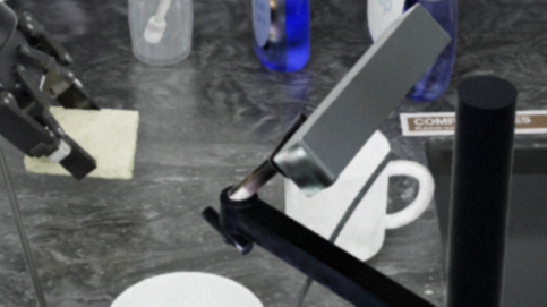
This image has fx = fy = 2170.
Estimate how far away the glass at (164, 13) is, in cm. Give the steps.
Physical size ≈ 5.7 cm
Opposite edges: (127, 13), (192, 13)
Apparent size = 192 − 127 = 65 px
Distance = focal length × physical size ÷ apparent size = 2170 × 5.7 ÷ 65 = 190.3 cm
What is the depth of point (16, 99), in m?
1.70
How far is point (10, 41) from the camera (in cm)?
173.0
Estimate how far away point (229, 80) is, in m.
1.91
